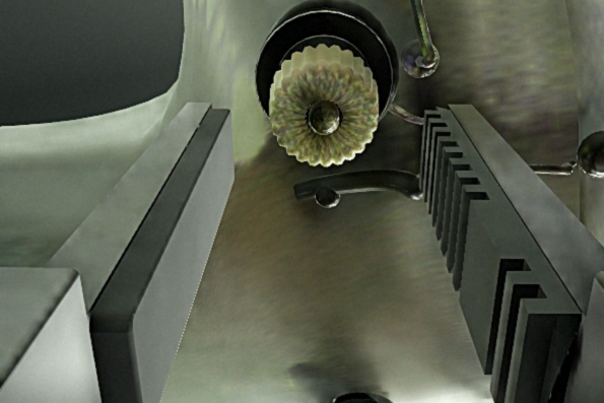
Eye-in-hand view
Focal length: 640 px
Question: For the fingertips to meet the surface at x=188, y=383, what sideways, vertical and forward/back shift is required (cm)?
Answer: 3.2 to the left, 6.8 down and 2.7 forward

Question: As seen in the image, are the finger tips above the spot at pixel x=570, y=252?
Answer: yes

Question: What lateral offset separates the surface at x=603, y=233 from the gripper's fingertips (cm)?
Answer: 5.7 to the right

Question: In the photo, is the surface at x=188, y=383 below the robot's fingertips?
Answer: yes

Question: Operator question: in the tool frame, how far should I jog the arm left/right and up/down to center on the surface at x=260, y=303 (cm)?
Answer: 1.5 to the left and 4.5 down

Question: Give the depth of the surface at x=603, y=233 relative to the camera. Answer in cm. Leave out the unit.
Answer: 13.4

